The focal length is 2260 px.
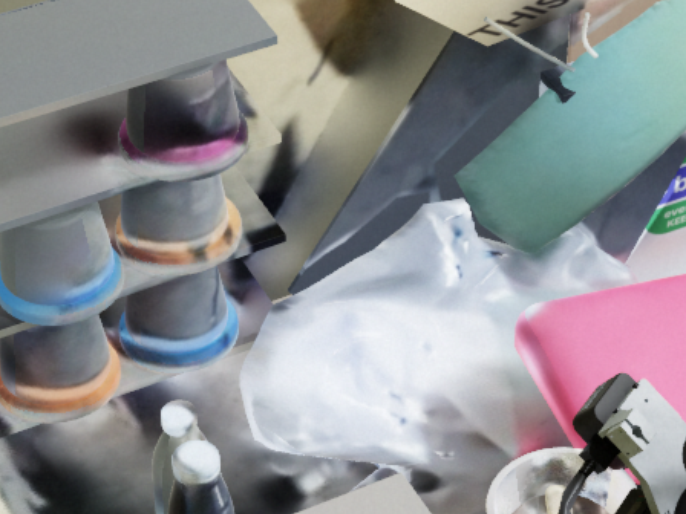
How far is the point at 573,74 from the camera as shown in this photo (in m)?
1.901

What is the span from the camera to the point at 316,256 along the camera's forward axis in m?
2.023

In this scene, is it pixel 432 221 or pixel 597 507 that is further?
pixel 432 221

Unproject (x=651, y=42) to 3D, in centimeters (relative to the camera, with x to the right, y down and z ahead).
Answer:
(26.0, -18.1, 189.0)

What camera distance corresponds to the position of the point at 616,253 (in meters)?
2.001

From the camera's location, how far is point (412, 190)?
6.625ft

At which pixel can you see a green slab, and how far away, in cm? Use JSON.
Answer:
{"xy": [672, 60], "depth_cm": 188.1}

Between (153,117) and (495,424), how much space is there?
38.8cm

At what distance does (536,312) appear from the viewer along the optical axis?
72.64 inches

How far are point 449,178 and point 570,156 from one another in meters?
0.167

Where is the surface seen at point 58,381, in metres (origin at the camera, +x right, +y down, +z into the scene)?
(-0.240, 0.106, 1.927)

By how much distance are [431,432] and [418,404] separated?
0.088 feet

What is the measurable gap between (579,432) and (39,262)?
2.194ft

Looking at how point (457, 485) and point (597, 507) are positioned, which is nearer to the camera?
point (597, 507)

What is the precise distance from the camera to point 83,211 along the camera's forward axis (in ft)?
6.035

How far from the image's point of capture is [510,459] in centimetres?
189.2

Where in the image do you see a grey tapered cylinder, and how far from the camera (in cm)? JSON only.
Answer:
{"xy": [186, 146], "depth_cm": 182.5}

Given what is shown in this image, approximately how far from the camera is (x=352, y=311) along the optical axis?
76.88 inches
